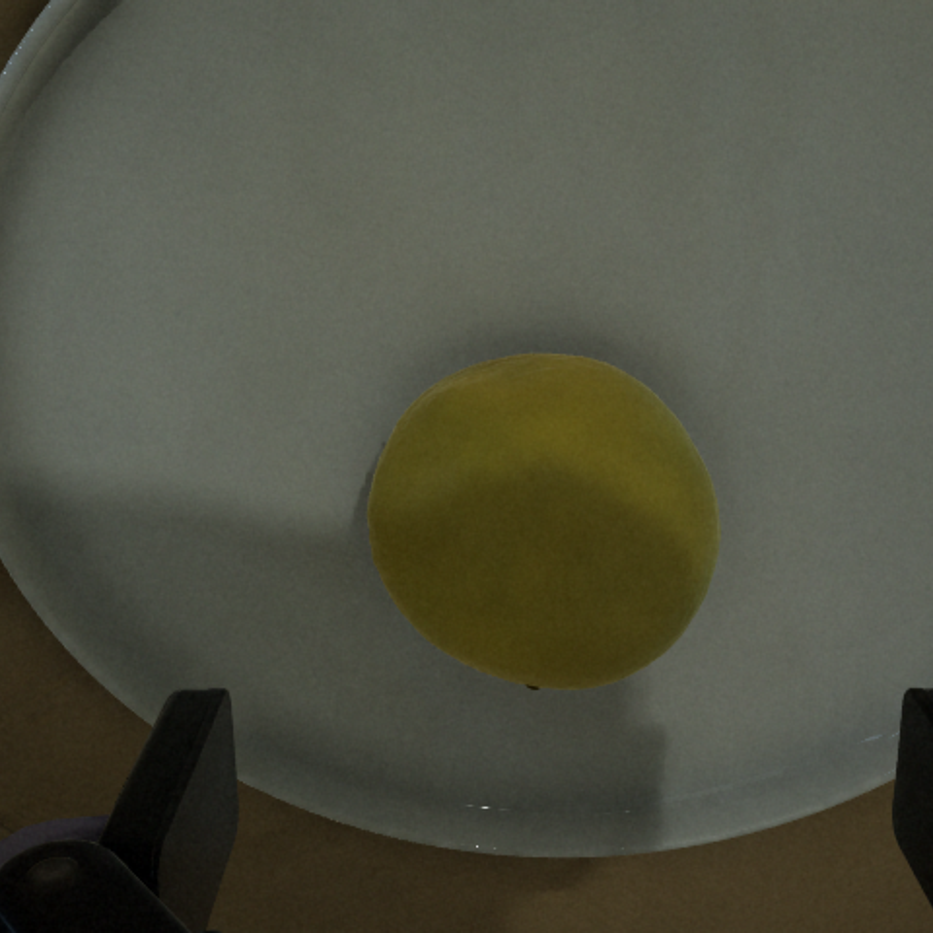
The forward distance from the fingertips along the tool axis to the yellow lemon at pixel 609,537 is 2 in.
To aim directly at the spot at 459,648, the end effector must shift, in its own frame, down.
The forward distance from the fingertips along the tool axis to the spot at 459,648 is 3 in.
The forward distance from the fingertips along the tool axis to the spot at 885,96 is 4 in.
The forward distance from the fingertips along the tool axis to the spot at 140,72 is 4 in.
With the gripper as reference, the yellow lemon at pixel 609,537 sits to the right.
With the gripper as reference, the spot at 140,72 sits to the left.
